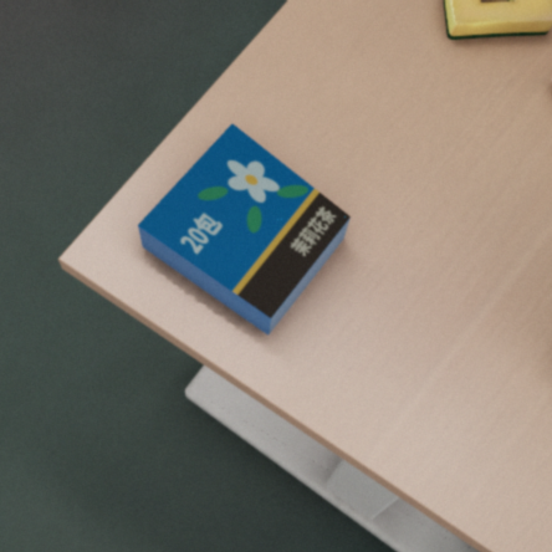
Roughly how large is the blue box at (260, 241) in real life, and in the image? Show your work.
Physical size ≈ 14.3 cm
Edge pixels: (180, 179), (310, 281)
Apparent size = √((310 - 180)² + (281 - 179)²) = 165 px
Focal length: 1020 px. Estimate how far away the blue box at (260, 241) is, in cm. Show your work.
Depth = focal length × physical size / apparent size = 1020 × 14.3 / 165 = 88.4 cm
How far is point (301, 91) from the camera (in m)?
0.959
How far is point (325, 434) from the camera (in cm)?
87.2
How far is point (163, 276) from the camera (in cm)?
90.9
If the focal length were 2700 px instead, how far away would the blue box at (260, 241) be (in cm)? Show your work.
Depth = focal length × physical size / apparent size = 2700 × 14.3 / 165 = 234.0 cm
